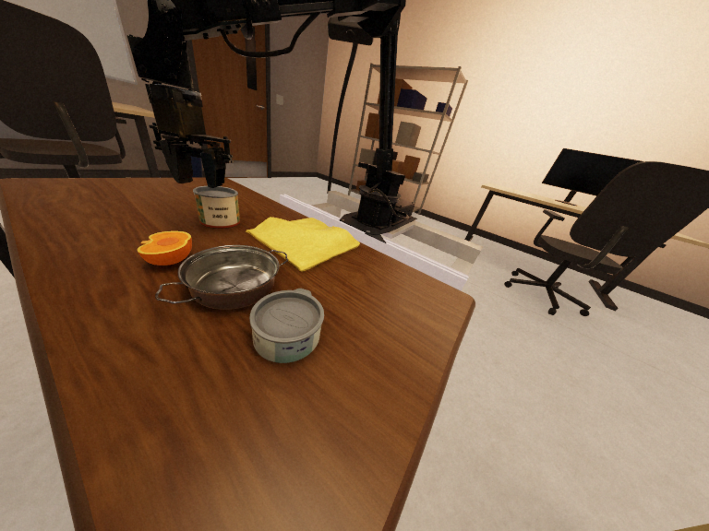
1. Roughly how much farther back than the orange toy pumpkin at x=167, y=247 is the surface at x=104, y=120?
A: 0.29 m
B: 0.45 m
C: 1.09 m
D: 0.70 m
C
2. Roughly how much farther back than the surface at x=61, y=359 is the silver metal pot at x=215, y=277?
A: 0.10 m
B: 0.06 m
A
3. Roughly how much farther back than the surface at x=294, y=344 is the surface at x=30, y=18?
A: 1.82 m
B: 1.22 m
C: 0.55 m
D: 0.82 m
D
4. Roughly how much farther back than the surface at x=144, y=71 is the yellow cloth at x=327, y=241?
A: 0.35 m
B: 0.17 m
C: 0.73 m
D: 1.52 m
B
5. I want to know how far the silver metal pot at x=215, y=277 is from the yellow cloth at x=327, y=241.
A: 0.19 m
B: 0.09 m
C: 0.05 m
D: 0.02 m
A
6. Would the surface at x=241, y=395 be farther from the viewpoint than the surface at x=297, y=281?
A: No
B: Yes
A
